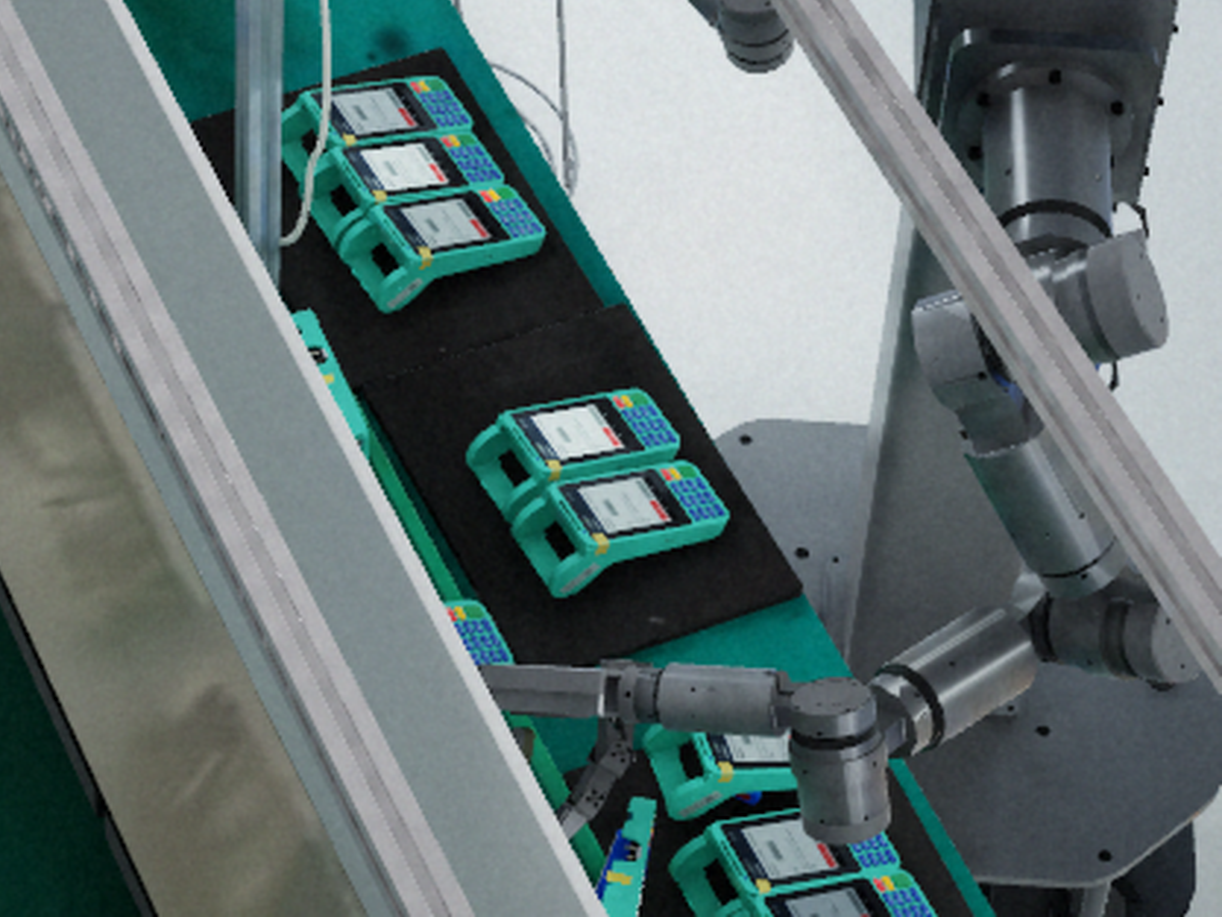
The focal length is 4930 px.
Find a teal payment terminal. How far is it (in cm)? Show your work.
Location: (684, 499)
Opposite edges: (527, 553), (706, 482)
Apparent span = √((706 - 527)² + (553 - 482)²) = 193 px
Real span ≈ 16.6 cm
Distance = focal length × real span / apparent span = 4930 × 16.6 / 193 = 424.0 cm
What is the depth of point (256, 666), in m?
3.139
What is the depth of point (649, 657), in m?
4.091
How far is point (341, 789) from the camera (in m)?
2.484
